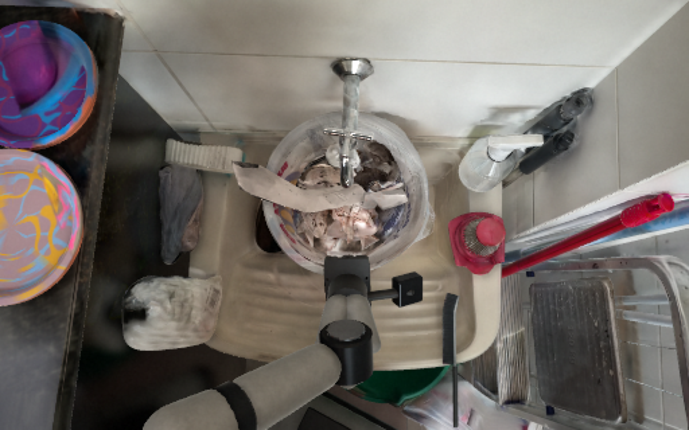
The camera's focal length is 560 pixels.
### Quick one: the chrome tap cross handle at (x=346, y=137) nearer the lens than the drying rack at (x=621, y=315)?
Yep.

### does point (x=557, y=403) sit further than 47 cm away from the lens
Yep.

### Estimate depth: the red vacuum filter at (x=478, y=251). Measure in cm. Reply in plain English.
Judging by eye, the red vacuum filter at (x=478, y=251) is 97.0 cm from the camera.

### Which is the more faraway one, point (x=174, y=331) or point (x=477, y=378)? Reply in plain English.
In terms of distance to the camera, between point (x=174, y=331) and point (x=477, y=378) the larger belongs to point (x=477, y=378).

